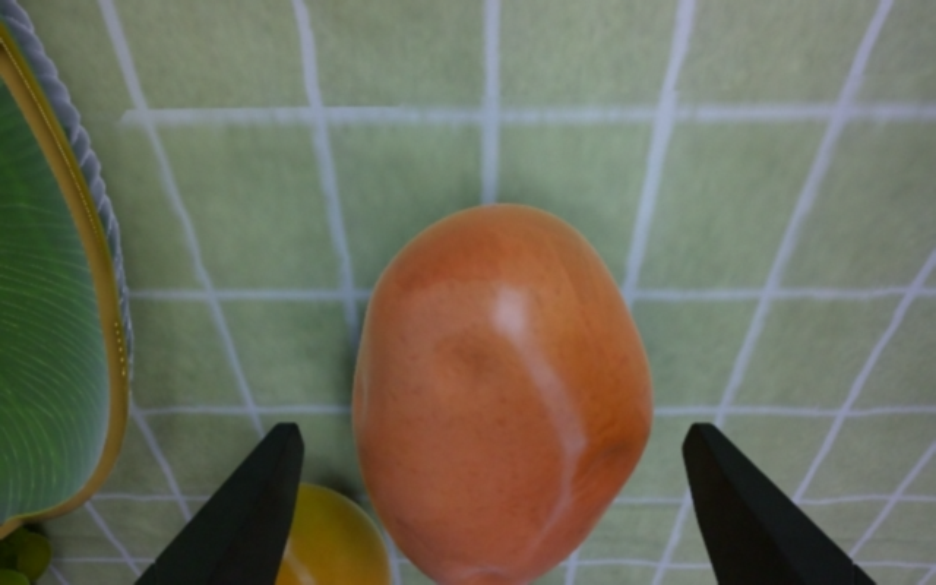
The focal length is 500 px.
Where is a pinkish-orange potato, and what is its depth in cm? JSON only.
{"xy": [530, 391], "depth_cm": 8.7}
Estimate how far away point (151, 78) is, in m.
0.109
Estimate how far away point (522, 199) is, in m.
0.124
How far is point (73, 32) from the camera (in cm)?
10.4
